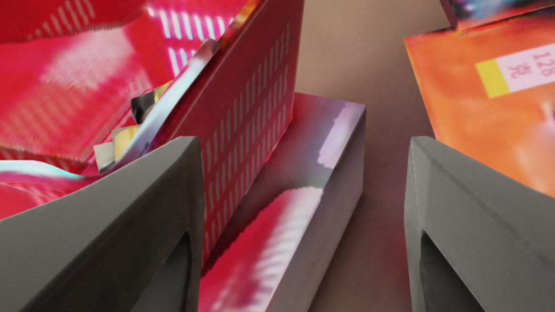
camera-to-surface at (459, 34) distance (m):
0.35
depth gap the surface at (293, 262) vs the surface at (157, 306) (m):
0.58
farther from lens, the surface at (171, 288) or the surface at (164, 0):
surface at (164, 0)
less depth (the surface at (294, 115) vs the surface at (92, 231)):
surface at (92, 231)
